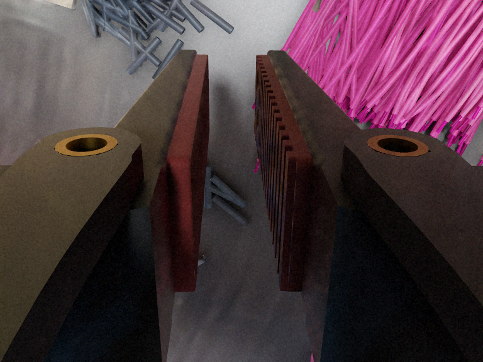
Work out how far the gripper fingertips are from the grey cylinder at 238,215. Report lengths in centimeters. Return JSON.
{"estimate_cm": 10.0}
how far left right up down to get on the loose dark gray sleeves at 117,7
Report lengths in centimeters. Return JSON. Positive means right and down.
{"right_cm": -4.6, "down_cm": -1.4}
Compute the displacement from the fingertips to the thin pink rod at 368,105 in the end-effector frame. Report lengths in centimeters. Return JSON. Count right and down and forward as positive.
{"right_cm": 5.1, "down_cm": 1.7, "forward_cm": 4.7}
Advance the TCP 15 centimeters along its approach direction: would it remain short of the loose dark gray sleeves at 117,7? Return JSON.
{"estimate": false}
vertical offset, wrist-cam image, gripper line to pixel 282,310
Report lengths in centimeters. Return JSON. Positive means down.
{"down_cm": 12.6}
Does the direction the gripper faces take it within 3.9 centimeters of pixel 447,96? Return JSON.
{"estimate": false}
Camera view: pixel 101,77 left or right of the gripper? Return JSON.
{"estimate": "left"}
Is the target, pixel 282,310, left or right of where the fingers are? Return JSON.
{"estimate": "right"}
